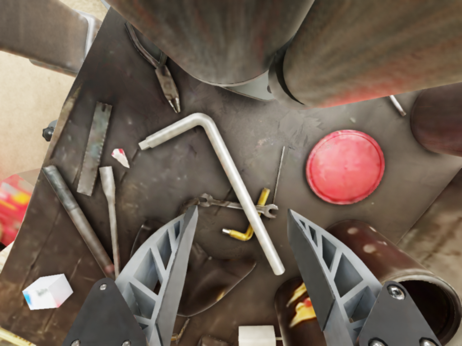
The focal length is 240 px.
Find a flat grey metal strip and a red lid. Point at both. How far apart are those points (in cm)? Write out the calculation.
Flat grey metal strip: at (96, 134), depth: about 36.2 cm
Red lid: at (334, 166), depth: about 35.4 cm
Gap in the image plane: about 35.3 cm
Depth gap = 36.2 - 35.4 = 0.8 cm
Straight-line distance = sqrt(gap in the image plane^2 + depth gap^2) = sqrt(35.3^2 + 0.8^2) = 35.3 cm
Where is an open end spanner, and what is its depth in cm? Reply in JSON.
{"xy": [208, 197], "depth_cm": 37.5}
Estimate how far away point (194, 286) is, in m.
0.382
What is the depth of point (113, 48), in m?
0.340
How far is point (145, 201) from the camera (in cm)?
38.6
